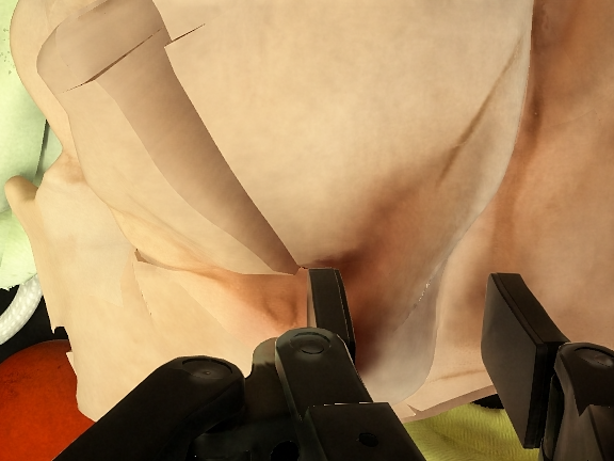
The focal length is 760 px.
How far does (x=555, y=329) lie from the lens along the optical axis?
0.473 ft

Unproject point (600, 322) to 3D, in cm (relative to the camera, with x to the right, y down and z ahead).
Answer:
(7.7, 2.4, 20.3)

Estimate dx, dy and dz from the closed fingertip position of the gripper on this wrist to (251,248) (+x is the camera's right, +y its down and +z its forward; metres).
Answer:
(-0.037, -0.015, 0.001)

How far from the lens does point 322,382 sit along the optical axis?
4.43 inches

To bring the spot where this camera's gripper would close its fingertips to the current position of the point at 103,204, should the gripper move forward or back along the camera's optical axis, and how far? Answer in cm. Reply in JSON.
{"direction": "forward", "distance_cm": 6.6}

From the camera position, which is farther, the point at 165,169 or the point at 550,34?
the point at 550,34

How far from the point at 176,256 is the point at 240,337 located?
0.097 ft

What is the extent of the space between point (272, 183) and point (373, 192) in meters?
0.024

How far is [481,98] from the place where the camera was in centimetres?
15.3

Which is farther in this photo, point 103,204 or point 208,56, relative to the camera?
point 103,204

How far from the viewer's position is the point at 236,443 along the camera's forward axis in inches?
4.70

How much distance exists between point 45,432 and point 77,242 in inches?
5.21

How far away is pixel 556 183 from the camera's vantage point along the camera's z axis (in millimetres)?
191

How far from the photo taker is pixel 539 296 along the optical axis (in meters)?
0.203

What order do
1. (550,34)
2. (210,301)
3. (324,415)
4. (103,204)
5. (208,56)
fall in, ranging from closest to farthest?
(324,415) < (208,56) < (550,34) < (210,301) < (103,204)

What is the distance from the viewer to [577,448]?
0.113 meters

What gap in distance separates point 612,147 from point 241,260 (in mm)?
93

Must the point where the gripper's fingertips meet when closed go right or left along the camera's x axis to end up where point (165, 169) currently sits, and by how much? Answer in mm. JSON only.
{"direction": "left", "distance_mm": 54}

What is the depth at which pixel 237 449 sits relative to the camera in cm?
12.0

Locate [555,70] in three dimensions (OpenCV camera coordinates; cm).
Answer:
(6.1, -3.9, 18.7)

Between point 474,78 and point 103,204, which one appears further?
point 103,204

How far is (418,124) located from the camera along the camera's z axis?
156mm

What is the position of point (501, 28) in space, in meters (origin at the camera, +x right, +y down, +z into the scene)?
(0.037, -0.038, 0.146)

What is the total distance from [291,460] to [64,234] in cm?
15.8

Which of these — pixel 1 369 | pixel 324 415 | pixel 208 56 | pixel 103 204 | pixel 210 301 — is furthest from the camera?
pixel 1 369

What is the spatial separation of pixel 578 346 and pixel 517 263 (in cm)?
7.1

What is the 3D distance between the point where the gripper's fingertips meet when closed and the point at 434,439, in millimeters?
230
